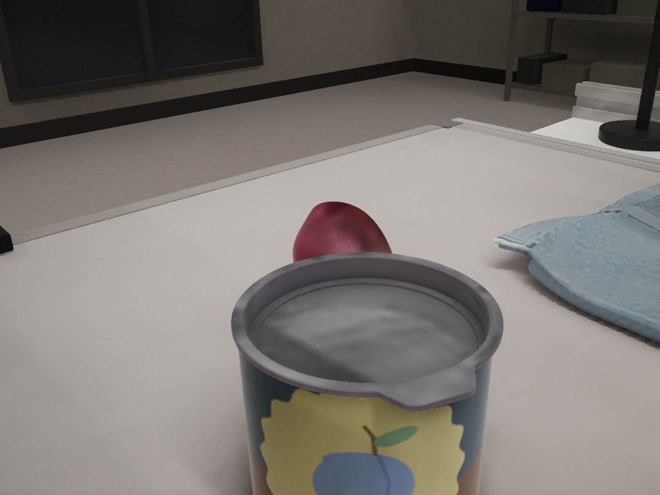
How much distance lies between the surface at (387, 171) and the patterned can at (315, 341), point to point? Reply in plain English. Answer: approx 28.8 cm
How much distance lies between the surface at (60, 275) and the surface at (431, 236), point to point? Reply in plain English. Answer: approx 18.4 cm
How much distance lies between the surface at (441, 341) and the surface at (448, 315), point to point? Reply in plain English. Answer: approx 1.3 cm
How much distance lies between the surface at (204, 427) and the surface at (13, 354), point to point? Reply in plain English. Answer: approx 9.1 cm
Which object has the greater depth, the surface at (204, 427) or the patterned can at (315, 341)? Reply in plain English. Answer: It's the surface at (204, 427).
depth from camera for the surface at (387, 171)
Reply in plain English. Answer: Approximately 43.6 cm.
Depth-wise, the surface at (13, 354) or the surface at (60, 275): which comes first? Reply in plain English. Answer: The surface at (13, 354) is nearer the lens.
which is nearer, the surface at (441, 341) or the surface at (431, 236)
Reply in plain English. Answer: Going with the surface at (441, 341).
